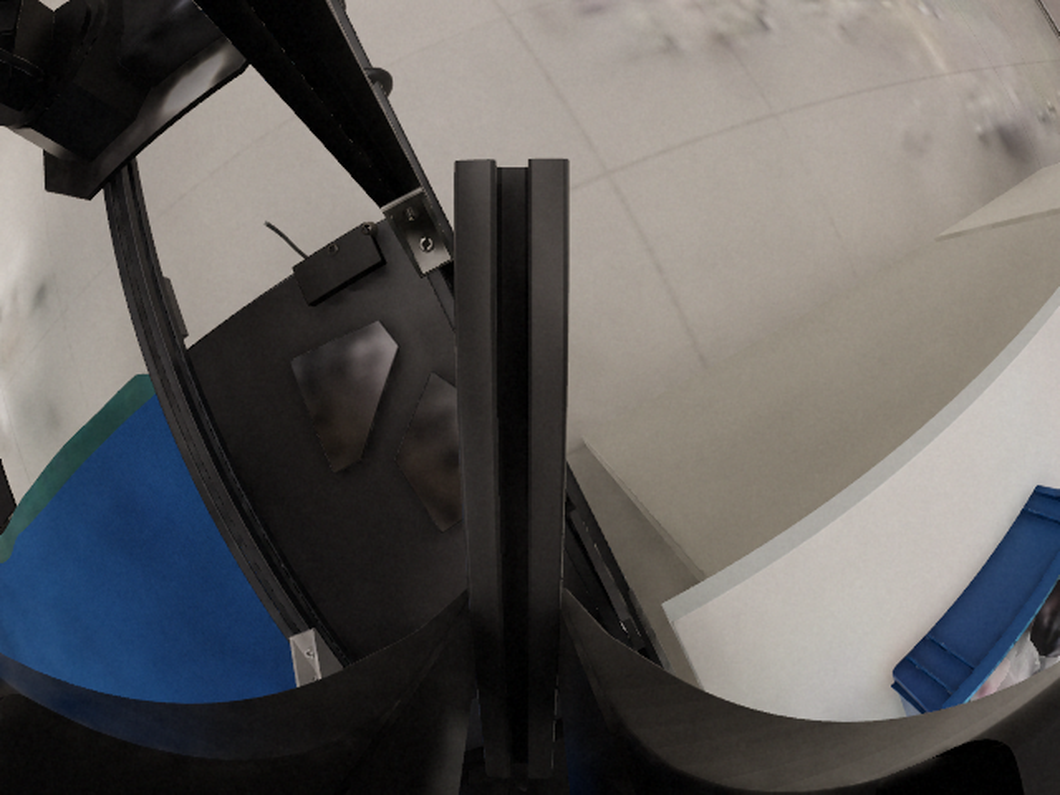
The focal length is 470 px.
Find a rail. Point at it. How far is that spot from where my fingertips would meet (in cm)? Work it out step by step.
Where the fingertips would meet: pixel (513, 599), depth ≈ 11.4 cm
Rail: pixel (532, 317), depth ≈ 7.9 cm
Forward = object depth − fingertip depth = 7.9 − 11.4 = -3.5 cm
Right of the fingertips ≈ 0.5 cm
Down from the fingertips ≈ -6.5 cm
Total distance = √(forward² + right² + down²) = √((-3.5)² + 0.5² + (-6.5)²) = 7.4 cm
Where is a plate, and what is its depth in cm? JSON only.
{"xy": [342, 378], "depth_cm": 22.6}
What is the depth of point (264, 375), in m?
0.229
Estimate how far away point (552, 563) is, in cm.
9.0
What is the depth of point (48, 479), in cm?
22.4
